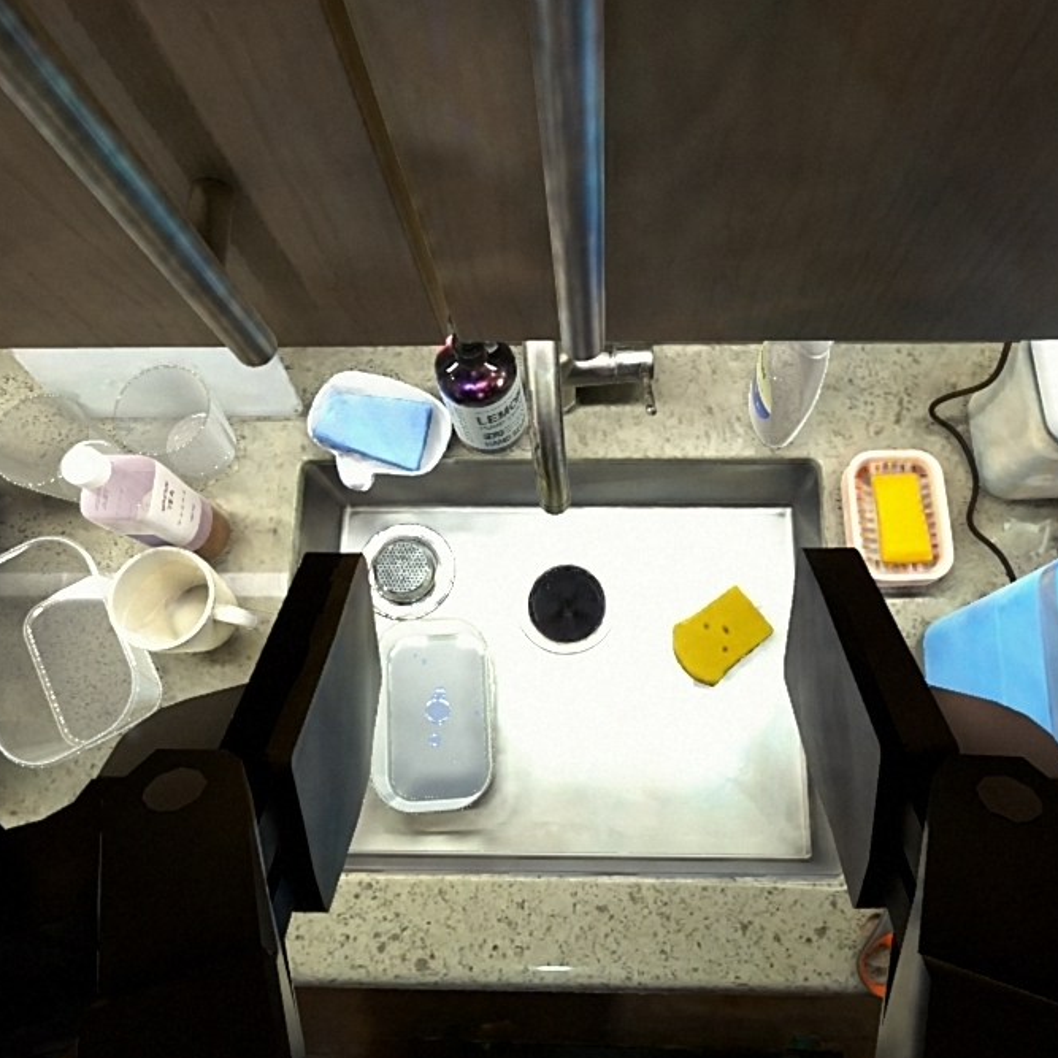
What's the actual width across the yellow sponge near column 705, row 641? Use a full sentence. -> A gripper closing on the yellow sponge near column 705, row 641 needs an opening of about 68 millimetres.
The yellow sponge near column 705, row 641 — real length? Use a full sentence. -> The physical length of the yellow sponge near column 705, row 641 comes to roughly 106 millimetres.
